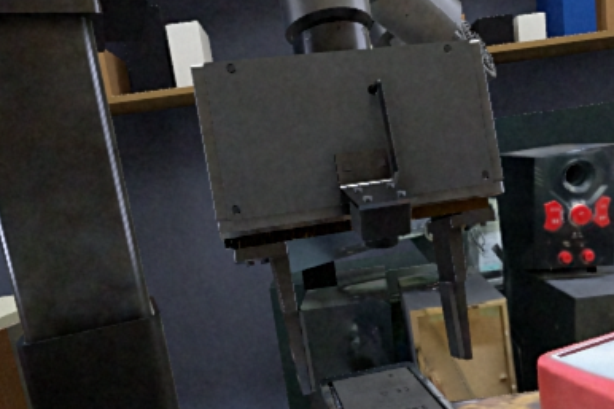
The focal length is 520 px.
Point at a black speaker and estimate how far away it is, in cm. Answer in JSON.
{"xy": [546, 183], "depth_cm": 88.7}
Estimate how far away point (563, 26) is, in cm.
153.9
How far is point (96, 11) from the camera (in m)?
0.572
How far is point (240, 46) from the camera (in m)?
1.665
